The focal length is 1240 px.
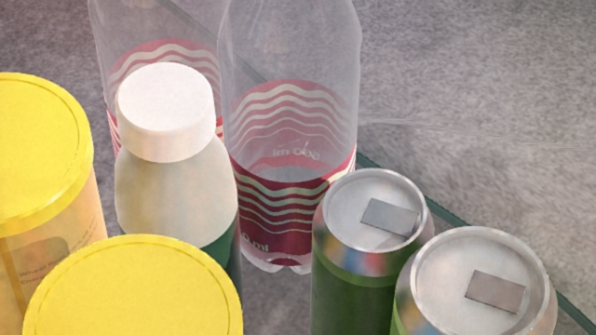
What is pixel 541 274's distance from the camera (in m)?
0.502

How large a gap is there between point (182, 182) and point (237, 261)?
8.0 centimetres

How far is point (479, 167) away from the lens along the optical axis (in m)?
1.178

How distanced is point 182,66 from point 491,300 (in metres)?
0.158

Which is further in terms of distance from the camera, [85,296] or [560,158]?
[560,158]

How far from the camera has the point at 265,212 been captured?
1.946 ft

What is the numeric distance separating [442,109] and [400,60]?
7.5 centimetres

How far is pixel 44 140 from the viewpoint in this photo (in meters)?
0.448

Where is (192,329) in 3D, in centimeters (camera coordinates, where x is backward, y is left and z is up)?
(-40.0, 3.4, -5.2)

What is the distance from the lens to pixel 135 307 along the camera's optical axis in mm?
405

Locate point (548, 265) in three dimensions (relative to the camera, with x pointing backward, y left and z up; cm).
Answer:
(-110.9, -22.4, -8.8)

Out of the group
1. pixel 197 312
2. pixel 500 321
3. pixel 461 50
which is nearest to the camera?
pixel 197 312

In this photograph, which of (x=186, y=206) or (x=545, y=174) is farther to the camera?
(x=545, y=174)

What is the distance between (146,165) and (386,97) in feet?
2.423

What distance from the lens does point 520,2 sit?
1319mm

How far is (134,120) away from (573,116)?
2.623 ft

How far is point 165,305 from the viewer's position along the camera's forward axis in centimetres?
40.5

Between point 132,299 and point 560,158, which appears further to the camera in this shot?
point 560,158

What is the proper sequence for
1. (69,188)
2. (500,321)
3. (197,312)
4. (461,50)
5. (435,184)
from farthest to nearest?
(461,50) > (435,184) > (500,321) > (69,188) > (197,312)

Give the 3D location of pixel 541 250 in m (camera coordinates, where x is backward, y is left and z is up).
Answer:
(-1.119, -0.220, -0.075)

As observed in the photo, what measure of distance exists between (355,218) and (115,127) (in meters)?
0.139

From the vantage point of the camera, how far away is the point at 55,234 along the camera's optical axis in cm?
44.7

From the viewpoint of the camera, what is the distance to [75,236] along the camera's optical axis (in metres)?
0.459
